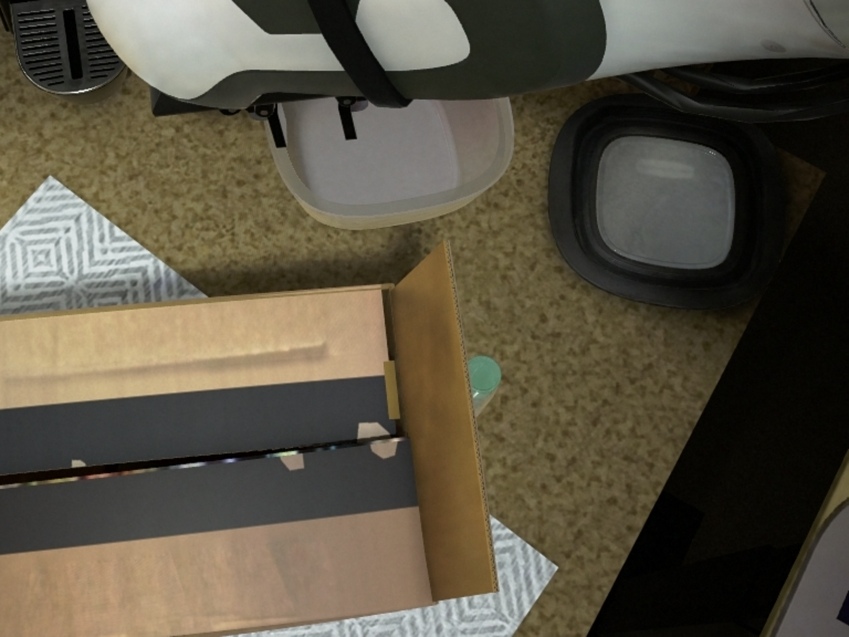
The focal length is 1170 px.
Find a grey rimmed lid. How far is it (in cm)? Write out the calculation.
Position in the image: (658, 248)
Edges: (548, 174), (784, 233)
Apparent size = sqrt((784 - 548)**2 + (233 - 174)**2) = 243 px
Physical size ~ 18.2 cm
Distance = focal length * physical size / apparent size = 1170 * 18.2 / 243 = 87.6 cm
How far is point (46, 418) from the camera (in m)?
0.60
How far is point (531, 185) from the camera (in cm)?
90.5
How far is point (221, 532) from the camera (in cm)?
58.0
